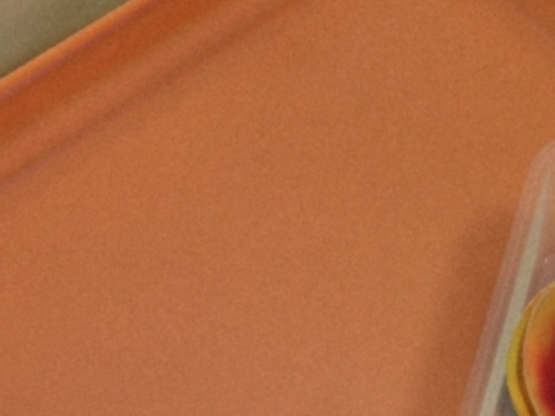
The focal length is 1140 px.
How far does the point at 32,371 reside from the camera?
0.20 m

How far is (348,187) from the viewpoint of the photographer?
221 mm

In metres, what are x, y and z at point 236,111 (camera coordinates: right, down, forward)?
(-0.008, -0.019, 0.230)

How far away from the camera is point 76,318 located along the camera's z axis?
0.20 metres

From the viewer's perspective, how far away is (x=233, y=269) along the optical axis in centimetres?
21.1

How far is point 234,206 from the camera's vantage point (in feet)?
0.71

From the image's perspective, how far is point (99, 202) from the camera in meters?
0.22

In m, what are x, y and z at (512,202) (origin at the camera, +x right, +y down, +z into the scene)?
(0.045, -0.001, 0.219)

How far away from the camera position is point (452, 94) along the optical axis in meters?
0.23

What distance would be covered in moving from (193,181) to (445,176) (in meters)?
0.05

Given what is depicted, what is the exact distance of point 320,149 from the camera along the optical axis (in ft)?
0.74

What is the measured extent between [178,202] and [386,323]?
0.152 feet

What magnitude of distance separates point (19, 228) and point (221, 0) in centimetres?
6.3

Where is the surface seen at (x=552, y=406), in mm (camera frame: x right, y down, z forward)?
(44, 32, 180)

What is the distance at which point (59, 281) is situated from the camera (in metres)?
0.21

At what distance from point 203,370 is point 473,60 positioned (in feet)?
0.29
